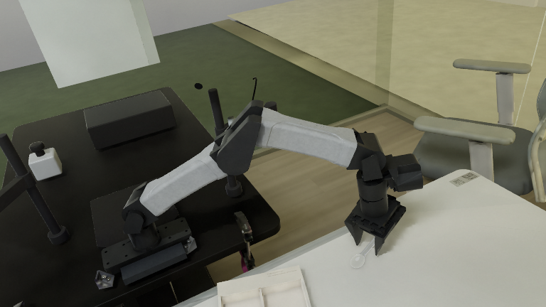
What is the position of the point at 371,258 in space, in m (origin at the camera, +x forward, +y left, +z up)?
(0.841, -0.221, -0.236)

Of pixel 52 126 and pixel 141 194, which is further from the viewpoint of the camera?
pixel 52 126

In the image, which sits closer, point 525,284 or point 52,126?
point 525,284

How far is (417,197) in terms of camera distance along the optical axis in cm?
99.3

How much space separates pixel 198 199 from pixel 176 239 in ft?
0.698

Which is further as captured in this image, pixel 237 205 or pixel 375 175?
pixel 237 205

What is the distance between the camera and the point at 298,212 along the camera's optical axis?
2064mm

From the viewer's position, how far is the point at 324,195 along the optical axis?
2.166m

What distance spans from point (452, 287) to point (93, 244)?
2.770ft

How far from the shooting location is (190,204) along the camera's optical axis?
41.37 inches

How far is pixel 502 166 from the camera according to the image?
1497 millimetres

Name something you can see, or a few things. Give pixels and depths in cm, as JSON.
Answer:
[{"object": "clear plastic spoon", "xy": [355, 261], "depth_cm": 83.6}]

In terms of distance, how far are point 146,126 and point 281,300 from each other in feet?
2.898

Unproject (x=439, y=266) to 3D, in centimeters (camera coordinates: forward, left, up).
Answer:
(80.1, -35.5, -24.3)

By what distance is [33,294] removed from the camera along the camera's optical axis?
83.5cm

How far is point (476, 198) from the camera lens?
37.91 inches

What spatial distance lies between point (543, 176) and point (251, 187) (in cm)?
113.9

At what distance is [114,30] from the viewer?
187.3cm
